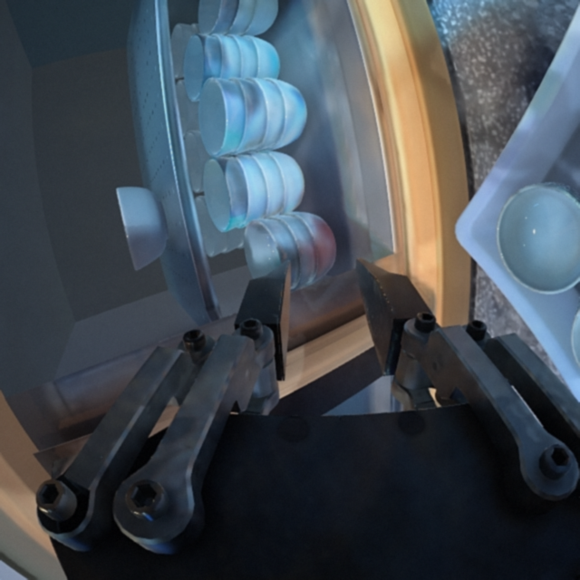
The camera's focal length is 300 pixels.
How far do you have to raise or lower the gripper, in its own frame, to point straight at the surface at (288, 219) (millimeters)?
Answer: down 48 mm
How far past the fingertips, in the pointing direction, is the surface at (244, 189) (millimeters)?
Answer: around 271 mm
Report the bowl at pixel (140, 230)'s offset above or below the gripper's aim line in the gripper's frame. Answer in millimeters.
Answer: down 32 mm
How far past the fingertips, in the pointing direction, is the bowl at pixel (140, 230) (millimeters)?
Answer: around 177 mm
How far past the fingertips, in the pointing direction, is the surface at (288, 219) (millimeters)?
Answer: around 267 mm
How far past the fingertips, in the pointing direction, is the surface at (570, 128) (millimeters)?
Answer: around 165 mm
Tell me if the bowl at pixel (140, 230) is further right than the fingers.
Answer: no
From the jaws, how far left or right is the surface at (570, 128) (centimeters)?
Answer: right 31.9 cm
